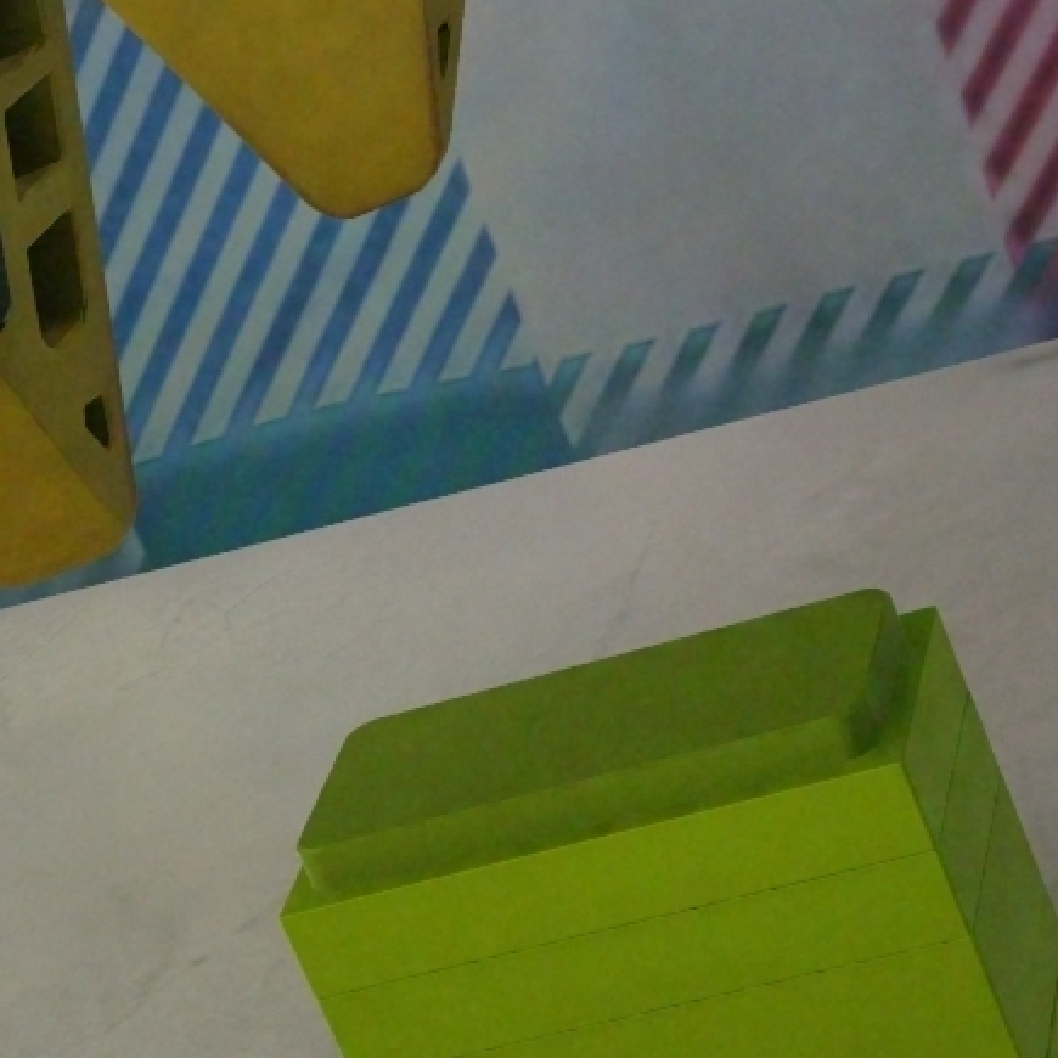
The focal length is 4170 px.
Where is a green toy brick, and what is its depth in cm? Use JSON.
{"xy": [638, 774], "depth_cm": 38.8}
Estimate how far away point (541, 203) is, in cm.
71.2
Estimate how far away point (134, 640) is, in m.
0.654
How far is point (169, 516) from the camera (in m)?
0.760
